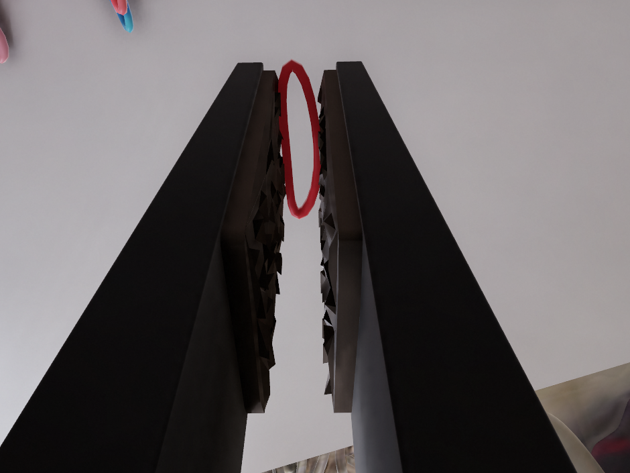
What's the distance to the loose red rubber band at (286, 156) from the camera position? 79 millimetres
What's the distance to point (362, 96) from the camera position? 61 millimetres
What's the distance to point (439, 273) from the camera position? 33 millimetres
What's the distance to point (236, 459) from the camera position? 46 millimetres
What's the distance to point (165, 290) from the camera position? 32 millimetres
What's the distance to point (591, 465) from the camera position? 592 millimetres
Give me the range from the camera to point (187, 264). 34 millimetres
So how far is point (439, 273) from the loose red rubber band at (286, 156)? 50 millimetres
